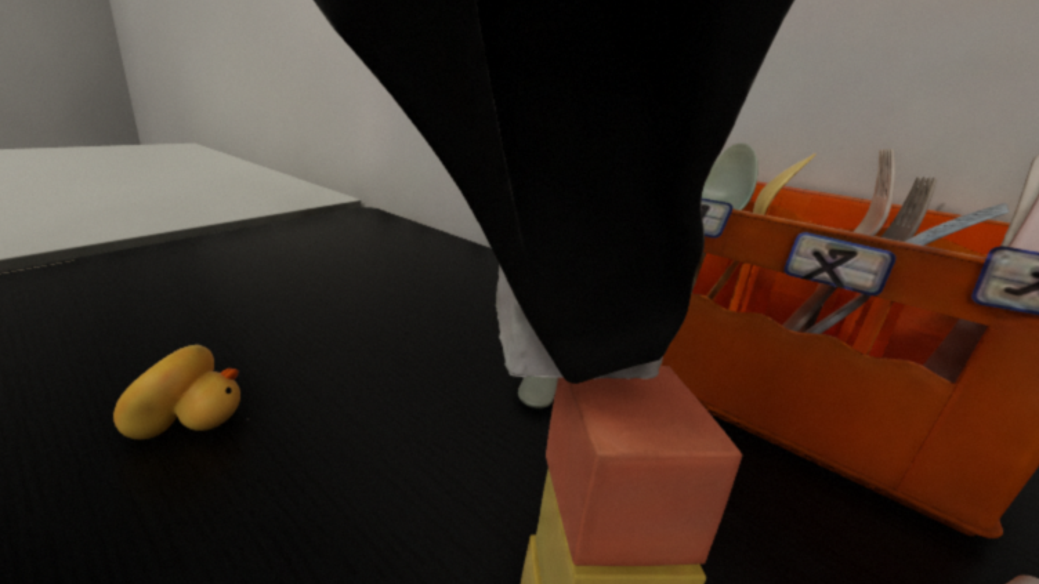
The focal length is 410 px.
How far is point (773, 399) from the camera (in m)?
0.228
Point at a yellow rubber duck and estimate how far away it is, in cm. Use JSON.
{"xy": [195, 378], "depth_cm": 21.2}
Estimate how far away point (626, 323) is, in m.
0.072
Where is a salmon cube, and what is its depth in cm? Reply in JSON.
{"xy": [637, 507], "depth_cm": 9.6}
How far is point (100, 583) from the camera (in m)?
0.149
